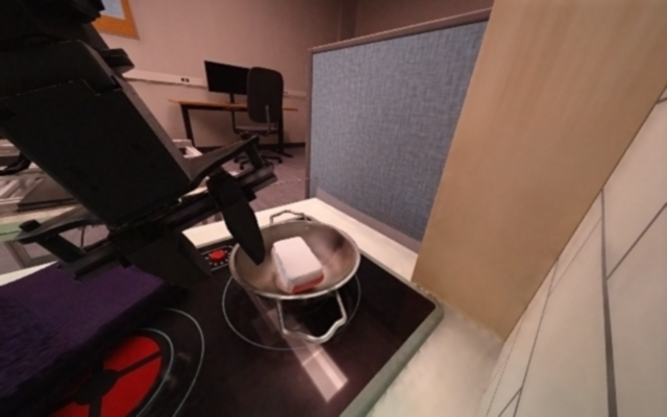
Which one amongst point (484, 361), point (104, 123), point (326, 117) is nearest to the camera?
point (104, 123)

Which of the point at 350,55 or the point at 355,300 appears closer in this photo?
the point at 355,300

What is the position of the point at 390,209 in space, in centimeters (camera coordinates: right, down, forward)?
(9.2, 0.1, 34.7)

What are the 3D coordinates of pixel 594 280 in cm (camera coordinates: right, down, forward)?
(6.0, 1.7, 4.9)

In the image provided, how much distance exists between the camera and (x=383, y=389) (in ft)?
0.377

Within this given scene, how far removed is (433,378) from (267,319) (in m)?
0.107

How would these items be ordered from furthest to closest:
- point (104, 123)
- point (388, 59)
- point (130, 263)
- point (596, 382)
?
point (388, 59)
point (130, 263)
point (104, 123)
point (596, 382)

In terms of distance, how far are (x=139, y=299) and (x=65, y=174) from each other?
10.6cm

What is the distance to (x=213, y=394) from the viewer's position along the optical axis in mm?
107

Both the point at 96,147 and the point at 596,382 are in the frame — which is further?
the point at 96,147

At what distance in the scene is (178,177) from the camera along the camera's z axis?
7.6 centimetres

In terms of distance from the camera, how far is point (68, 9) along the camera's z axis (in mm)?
66

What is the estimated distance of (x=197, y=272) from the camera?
0.117m

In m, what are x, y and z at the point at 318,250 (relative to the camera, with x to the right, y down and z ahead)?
(-0.015, 0.041, 0.208)

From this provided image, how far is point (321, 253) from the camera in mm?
205

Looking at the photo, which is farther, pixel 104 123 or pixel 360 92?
pixel 360 92

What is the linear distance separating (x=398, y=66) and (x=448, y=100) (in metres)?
0.086

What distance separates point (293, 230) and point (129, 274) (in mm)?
122

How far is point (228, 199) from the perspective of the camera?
0.359ft

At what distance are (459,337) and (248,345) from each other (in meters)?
0.140

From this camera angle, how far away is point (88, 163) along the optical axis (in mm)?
62

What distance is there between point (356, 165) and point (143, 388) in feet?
1.139

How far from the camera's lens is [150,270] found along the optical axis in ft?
0.330
